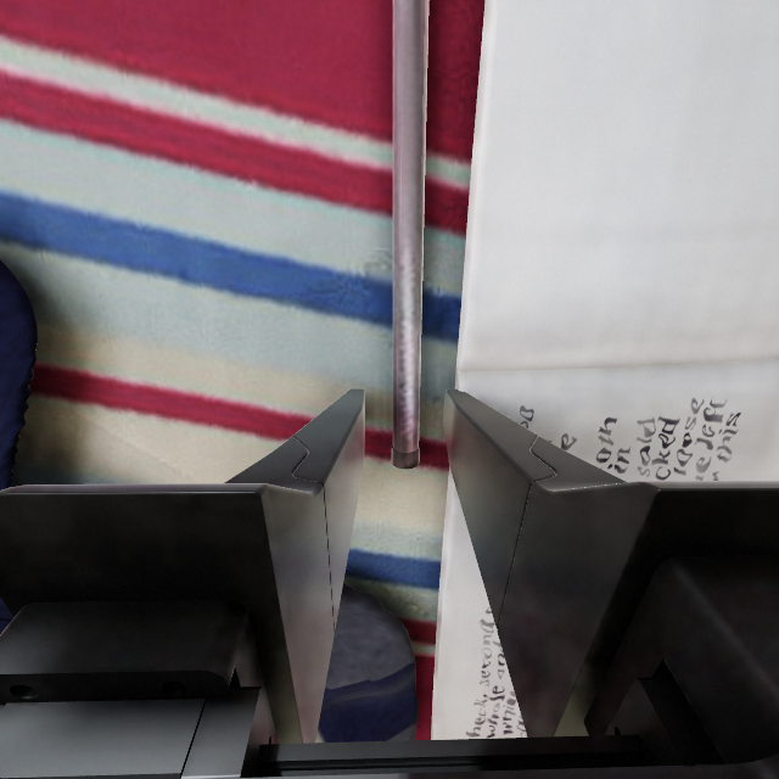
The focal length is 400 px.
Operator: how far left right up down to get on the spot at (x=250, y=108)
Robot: Left: 36 mm, up: 71 mm.
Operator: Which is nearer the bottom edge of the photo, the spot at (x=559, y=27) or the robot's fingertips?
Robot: The robot's fingertips.
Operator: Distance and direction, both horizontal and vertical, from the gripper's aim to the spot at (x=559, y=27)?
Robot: Right: 30 mm, up: 84 mm.
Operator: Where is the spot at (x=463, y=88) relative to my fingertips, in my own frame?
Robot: Right: 13 mm, up: 75 mm, forward: 14 mm.
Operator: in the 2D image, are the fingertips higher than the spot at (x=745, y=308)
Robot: No.
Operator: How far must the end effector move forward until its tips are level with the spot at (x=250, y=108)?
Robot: 13 mm.
